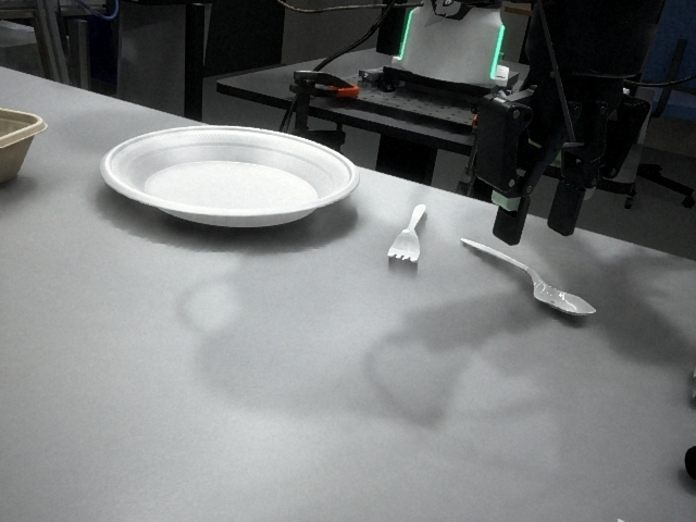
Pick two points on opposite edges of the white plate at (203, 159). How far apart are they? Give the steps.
Actual size ≈ 21.6 cm
Opposite edges: (101, 176), (359, 176)
Apparent size = 359 − 101 = 258 px
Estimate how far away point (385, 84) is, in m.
1.00
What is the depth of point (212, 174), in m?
0.62
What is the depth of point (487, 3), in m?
0.46
